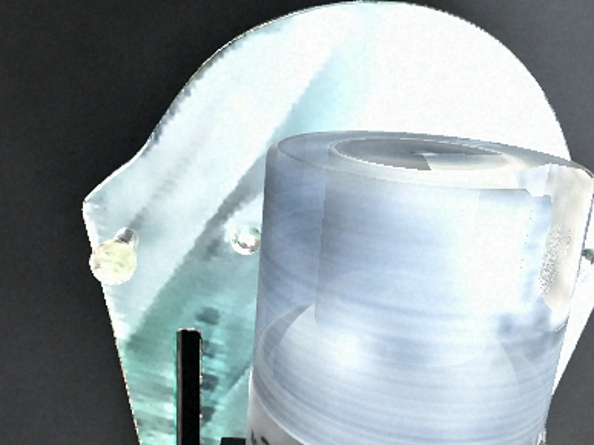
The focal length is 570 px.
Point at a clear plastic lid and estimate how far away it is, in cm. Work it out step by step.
Location: (378, 356)
Opposite edges: (258, 291), (567, 325)
Size in the image = sqrt((567 - 258)^2 + (325 - 291)^2) = 311 px
True size ≈ 5.2 cm
Depth = focal length * true size / size in the image = 570 * 5.2 / 311 = 9.5 cm
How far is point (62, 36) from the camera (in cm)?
19.7
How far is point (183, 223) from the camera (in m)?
0.20
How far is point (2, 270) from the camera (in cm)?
22.5
